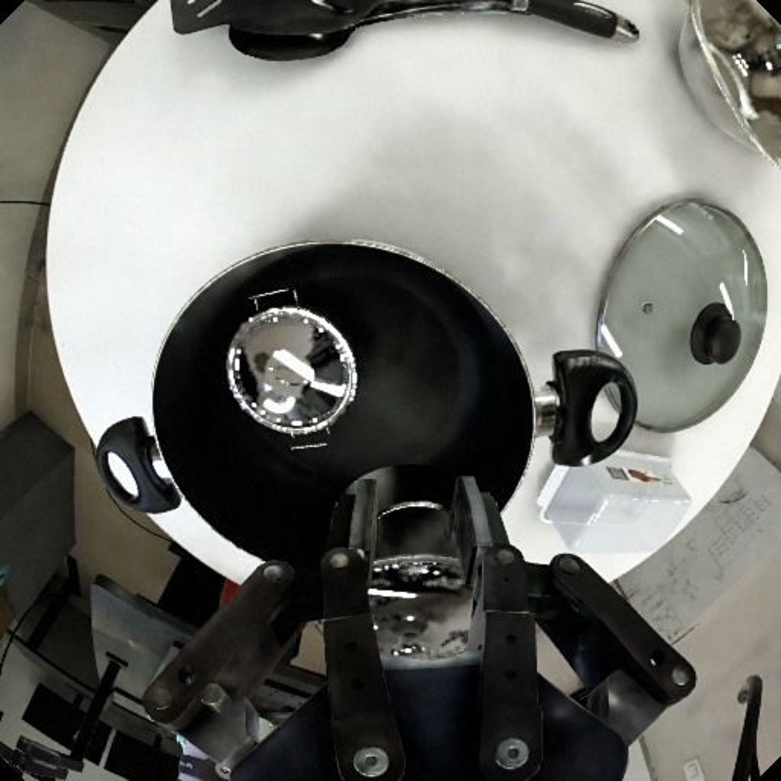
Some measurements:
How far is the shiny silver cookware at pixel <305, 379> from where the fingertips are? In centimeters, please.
14.8 centimeters away.
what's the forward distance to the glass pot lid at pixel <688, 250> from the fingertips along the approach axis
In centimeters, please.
Something like 14.4 centimeters.
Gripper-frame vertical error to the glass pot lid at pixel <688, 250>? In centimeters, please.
The gripper's vertical error to the glass pot lid at pixel <688, 250>, expressed in its own frame, is 11.2 centimeters up.
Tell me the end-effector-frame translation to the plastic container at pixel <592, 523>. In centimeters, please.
Travel 16.9 centimeters right, 12.6 centimeters down and 9.3 centimeters forward.
